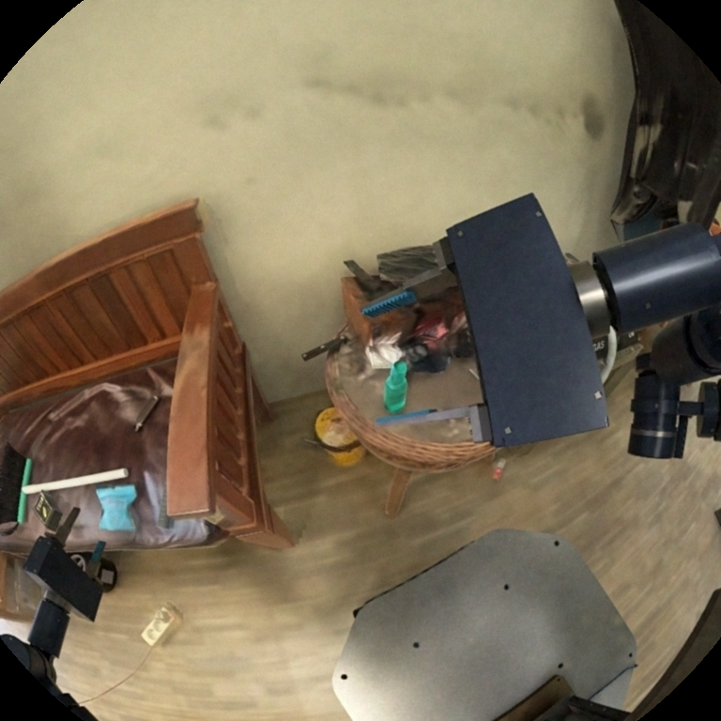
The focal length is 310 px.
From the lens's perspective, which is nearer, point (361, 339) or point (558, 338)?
point (558, 338)

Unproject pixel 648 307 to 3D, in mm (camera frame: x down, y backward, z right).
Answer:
(-31, -125, 166)

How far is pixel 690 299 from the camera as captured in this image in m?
0.107

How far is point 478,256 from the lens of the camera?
19.7 cm

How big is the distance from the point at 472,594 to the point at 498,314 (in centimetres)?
52.7

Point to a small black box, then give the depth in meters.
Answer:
(51, 514), 0.418 meters

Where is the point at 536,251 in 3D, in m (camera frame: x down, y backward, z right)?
(-0.070, -0.171, 0.113)

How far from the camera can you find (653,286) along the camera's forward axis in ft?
0.388

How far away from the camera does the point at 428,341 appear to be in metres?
0.727

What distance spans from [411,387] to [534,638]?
0.598 metres

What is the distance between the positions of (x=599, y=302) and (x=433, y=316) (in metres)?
0.530

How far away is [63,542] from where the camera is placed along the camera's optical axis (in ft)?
0.911

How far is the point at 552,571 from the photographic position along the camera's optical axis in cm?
43.2

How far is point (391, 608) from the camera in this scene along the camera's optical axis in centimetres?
42.7

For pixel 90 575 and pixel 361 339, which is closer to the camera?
pixel 90 575

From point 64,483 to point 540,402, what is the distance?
3.136 ft

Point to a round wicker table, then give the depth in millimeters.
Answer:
(406,451), 582 millimeters

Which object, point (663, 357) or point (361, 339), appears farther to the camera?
point (361, 339)

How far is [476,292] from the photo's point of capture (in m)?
0.196

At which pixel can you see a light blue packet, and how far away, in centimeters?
(107, 494), 47.2 centimeters
